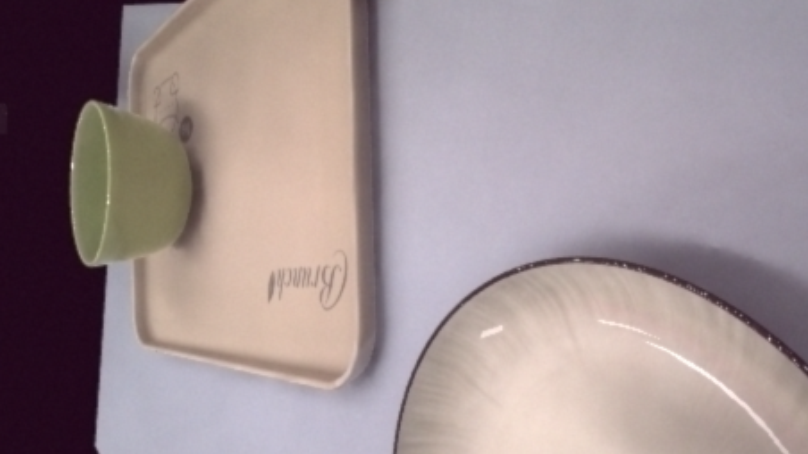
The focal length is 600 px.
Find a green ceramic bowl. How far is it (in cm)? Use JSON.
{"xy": [143, 188], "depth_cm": 42.3}
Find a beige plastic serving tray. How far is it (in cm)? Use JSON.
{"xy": [286, 213], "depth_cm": 36.3}
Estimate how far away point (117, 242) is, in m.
0.426
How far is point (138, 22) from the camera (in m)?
0.585
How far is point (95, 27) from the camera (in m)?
1.230
